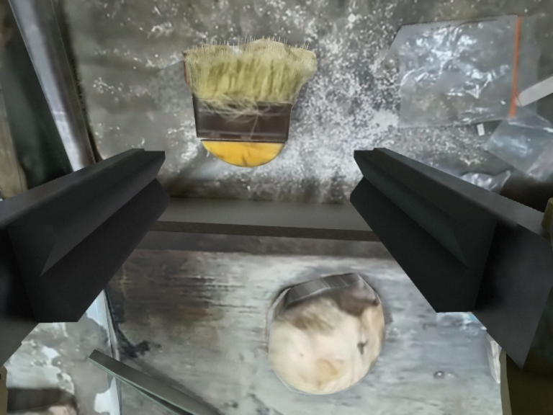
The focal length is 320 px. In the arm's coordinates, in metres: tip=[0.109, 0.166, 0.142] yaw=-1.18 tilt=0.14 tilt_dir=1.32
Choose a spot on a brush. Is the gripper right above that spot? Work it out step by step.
Brush: pixel (230, 91)
Where the gripper would land: (279, 146)
Error right in the image ≈ -0.037 m
Error up in the image ≈ 0.039 m
Image right, in the arm's axes = (cos(yaw), sin(yaw)) = (cos(-1.18), sin(-1.18)) = (0.381, -0.925)
Image up, in the arm's axes = (-sin(yaw), cos(yaw)) = (0.925, 0.381)
Move = error right × image right + error up × image up = -0.037 × (0.381, -0.925) + 0.039 × (0.925, 0.381) = (0.022, 0.049) m
Target = tip + move = (0.109, 0.166) + (0.022, 0.049) = (0.131, 0.215) m
Distance to move = √(0.022² + 0.049²) = 0.054 m
Lined up (within 0.02 m)? 0.054 ≥ 0.02, so no
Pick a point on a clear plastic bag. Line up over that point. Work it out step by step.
Clear plastic bag: pixel (412, 71)
Where the gripper would land: (279, 146)
Error right in the image ≈ 0.099 m
Error up in the image ≈ 0.053 m
Image right, in the arm's axes = (cos(yaw), sin(yaw)) = (cos(-1.18), sin(-1.18)) = (0.381, -0.925)
Image up, in the arm's axes = (-sin(yaw), cos(yaw)) = (0.925, 0.381)
Move = error right × image right + error up × image up = 0.099 × (0.381, -0.925) + 0.053 × (0.925, 0.381) = (0.087, -0.071) m
Target = tip + move = (0.109, 0.166) + (0.087, -0.071) = (0.196, 0.095) m
Distance to move = √(0.087² + (-0.071)²) = 0.112 m
Lined up before the move (within 0.02 m)? 0.112 ≥ 0.02, so no
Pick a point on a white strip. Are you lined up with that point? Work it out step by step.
White strip: pixel (538, 88)
Where the gripper would land: (279, 146)
Error right in the image ≈ 0.189 m
Error up in the image ≈ 0.040 m
Image right, in the arm's axes = (cos(yaw), sin(yaw)) = (cos(-1.18), sin(-1.18)) = (0.381, -0.925)
Image up, in the arm's axes = (-sin(yaw), cos(yaw)) = (0.925, 0.381)
Move = error right × image right + error up × image up = 0.189 × (0.381, -0.925) + 0.040 × (0.925, 0.381) = (0.109, -0.160) m
Target = tip + move = (0.109, 0.166) + (0.109, -0.160) = (0.218, 0.006) m
Distance to move = √(0.109² + (-0.160)²) = 0.194 m
Lined up (within 0.02 m)? 0.194 ≥ 0.02, so no
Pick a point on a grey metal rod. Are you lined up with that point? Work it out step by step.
Grey metal rod: pixel (42, 18)
Where the gripper would land: (279, 146)
Error right in the image ≈ -0.144 m
Error up in the image ≈ 0.080 m
Image right, in the arm's axes = (cos(yaw), sin(yaw)) = (cos(-1.18), sin(-1.18)) = (0.381, -0.925)
Image up, in the arm's axes = (-sin(yaw), cos(yaw)) = (0.925, 0.381)
Move = error right × image right + error up × image up = -0.144 × (0.381, -0.925) + 0.080 × (0.925, 0.381) = (0.019, 0.164) m
Target = tip + move = (0.109, 0.166) + (0.019, 0.164) = (0.128, 0.330) m
Distance to move = √(0.019² + 0.164²) = 0.165 m
Lined up (within 0.02 m)? 0.165 ≥ 0.02, so no
